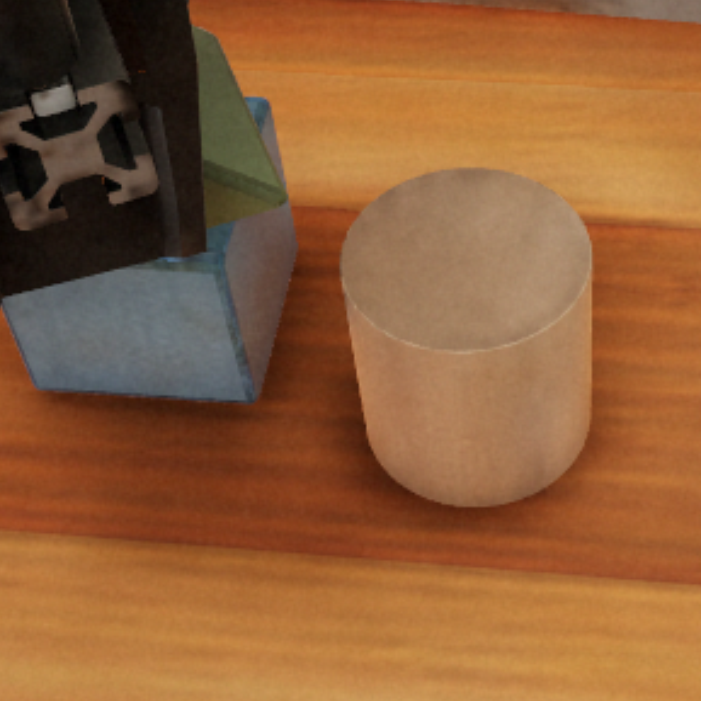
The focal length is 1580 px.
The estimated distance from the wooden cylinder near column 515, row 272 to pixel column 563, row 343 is 1.0 centimeters.
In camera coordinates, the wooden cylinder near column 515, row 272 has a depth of 17.7 centimeters.
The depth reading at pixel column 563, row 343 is 17.6 centimeters.
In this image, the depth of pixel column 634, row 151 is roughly 23.2 centimeters.
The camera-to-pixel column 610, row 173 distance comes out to 23.0 centimeters.
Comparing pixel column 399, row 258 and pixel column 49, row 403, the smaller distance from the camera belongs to pixel column 399, row 258.
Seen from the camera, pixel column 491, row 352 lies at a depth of 17.1 centimeters.
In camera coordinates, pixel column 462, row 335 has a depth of 17.2 centimeters.
